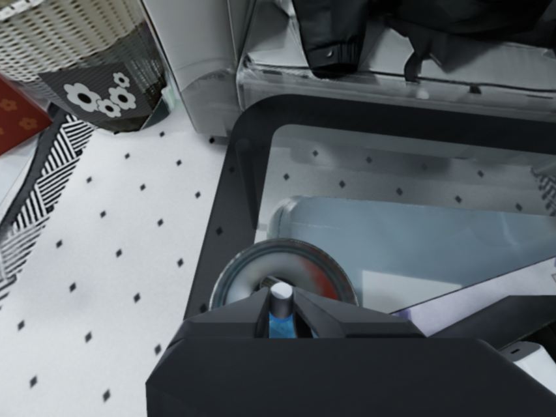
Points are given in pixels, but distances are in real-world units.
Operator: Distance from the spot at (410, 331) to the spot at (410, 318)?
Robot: 24.4 cm
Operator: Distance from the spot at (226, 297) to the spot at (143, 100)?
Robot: 86.4 cm
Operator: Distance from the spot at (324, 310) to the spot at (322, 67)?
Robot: 55.2 cm
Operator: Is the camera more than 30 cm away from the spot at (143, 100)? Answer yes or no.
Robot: yes
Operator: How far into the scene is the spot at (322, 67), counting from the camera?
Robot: 49.5 cm
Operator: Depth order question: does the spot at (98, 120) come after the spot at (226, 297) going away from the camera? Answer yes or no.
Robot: yes
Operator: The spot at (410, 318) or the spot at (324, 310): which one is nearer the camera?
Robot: the spot at (324, 310)
